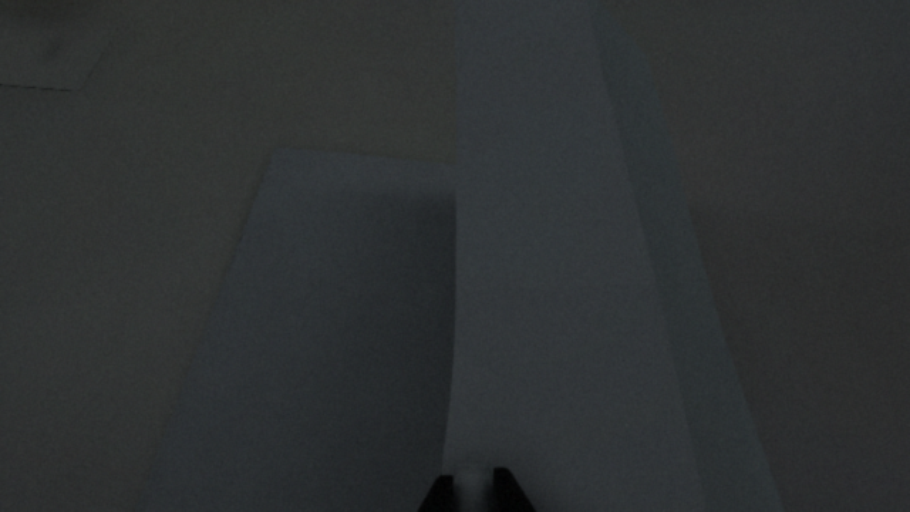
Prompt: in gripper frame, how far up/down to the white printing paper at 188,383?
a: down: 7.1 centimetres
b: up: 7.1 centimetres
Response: a

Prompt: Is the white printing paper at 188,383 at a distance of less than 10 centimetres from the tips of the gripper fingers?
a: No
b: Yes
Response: a

